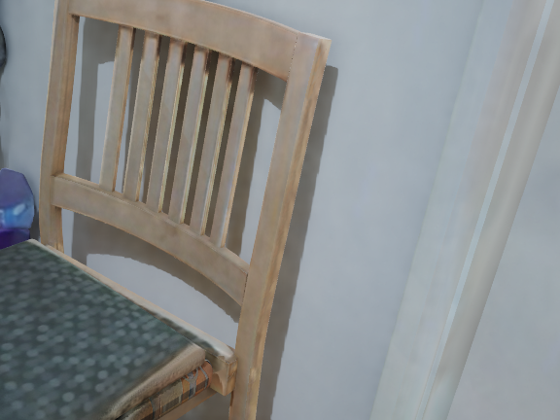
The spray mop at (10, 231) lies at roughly 130.0 centimetres from the camera.
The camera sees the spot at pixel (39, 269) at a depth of 97.0 centimetres.
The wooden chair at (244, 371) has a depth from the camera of 94.1 centimetres.
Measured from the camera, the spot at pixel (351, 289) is 90.5 centimetres away.
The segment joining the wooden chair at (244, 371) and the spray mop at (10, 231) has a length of 63.0 centimetres.
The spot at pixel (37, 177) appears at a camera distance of 131.2 centimetres.
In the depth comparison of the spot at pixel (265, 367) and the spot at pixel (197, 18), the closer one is the spot at pixel (197, 18).
